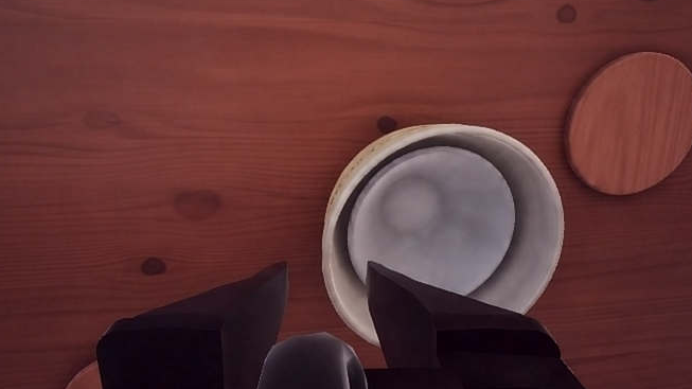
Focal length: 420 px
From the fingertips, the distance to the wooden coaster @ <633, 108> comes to 21.3 cm.
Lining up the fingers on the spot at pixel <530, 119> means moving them 12.1 cm right and 4.4 cm up.
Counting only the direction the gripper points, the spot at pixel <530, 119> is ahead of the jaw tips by 9.5 cm.
